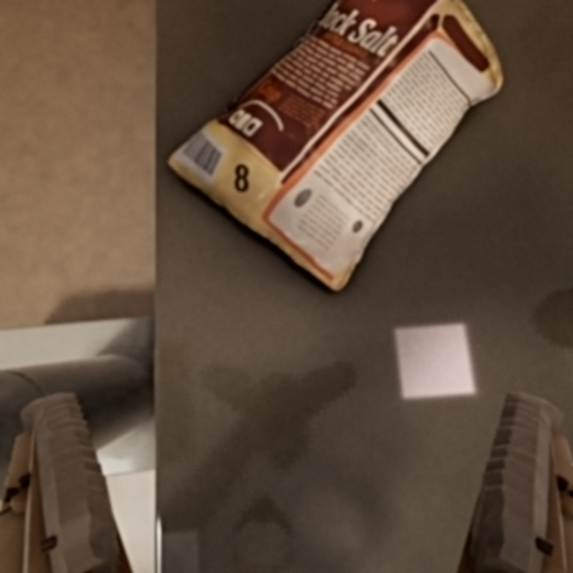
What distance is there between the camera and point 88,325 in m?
0.855

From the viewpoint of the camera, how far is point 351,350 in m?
0.296

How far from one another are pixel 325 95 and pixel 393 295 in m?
0.164

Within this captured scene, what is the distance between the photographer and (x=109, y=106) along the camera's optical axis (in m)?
1.244

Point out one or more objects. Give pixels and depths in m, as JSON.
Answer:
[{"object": "chip bag", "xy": [362, 136], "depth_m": 0.281}]

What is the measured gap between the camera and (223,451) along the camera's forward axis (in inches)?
11.03

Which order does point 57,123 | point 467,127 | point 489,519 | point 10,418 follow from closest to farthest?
point 489,519
point 467,127
point 10,418
point 57,123

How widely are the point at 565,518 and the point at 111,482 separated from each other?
47.90 inches

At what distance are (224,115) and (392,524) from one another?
0.346 meters

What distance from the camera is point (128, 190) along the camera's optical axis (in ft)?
3.919

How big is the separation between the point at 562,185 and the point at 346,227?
21.0 centimetres

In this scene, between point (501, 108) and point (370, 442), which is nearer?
point (370, 442)

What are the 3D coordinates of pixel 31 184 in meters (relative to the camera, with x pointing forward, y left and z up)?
(1.188, 0.824, 0.329)

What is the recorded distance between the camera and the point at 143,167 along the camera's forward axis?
121.0cm

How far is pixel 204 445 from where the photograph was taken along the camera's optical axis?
0.280 metres

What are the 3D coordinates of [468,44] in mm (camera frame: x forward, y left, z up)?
(298, -148, 197)

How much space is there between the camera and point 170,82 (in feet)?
1.092

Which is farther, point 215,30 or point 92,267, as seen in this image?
point 92,267
